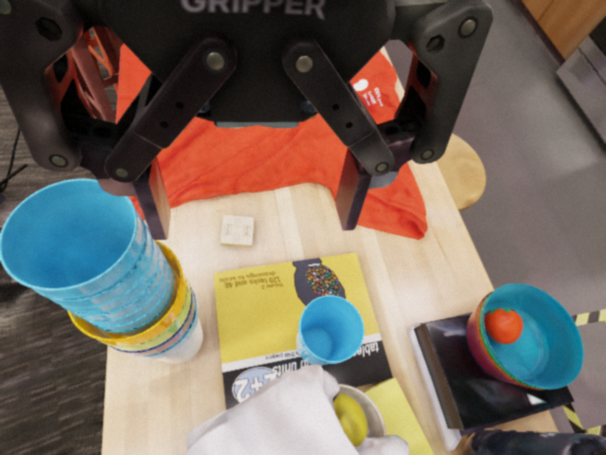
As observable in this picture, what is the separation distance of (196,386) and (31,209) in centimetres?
33.1

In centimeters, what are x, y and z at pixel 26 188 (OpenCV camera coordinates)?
(-129.8, -18.5, 164.5)

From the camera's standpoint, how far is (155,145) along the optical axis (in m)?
0.12

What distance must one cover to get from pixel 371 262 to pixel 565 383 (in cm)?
28.5

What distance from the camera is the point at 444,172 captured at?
1.12m

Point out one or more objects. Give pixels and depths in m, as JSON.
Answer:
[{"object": "black box", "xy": [450, 349], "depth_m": 0.468}, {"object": "light blue cup", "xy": [84, 247], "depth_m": 0.269}]

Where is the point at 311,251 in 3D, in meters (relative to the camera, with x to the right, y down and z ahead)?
(0.013, 0.040, 0.573)

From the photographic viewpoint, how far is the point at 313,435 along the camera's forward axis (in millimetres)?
336

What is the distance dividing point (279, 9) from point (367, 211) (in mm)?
534

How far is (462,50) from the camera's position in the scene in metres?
0.11

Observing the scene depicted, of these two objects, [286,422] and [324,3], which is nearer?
[324,3]

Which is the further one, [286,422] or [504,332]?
[504,332]

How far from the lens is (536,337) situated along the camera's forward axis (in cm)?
47.0

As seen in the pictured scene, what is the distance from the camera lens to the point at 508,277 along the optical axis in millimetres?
1762

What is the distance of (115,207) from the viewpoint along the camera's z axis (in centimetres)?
24.4

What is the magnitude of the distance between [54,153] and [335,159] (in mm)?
579

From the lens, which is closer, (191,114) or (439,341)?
(191,114)

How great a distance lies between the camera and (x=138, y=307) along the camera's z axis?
25.2 cm
